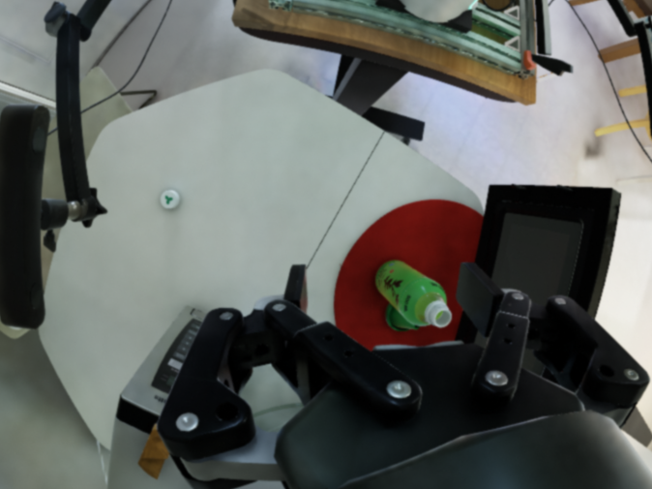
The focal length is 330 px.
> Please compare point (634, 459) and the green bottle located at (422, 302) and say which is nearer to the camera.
Point (634, 459)
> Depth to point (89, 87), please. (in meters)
0.672 m
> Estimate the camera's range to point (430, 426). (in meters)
0.067 m
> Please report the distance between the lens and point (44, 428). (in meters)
0.498 m
